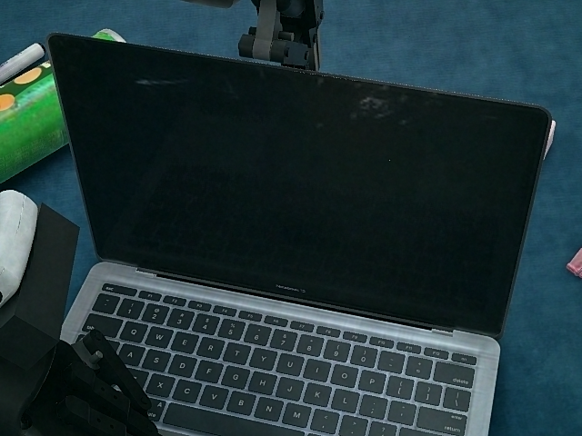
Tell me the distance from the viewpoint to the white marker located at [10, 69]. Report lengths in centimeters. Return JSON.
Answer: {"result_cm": 88.2}
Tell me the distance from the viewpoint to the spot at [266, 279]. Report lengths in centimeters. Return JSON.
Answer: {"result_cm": 69.6}
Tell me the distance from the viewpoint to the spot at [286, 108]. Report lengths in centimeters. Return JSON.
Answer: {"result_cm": 57.8}
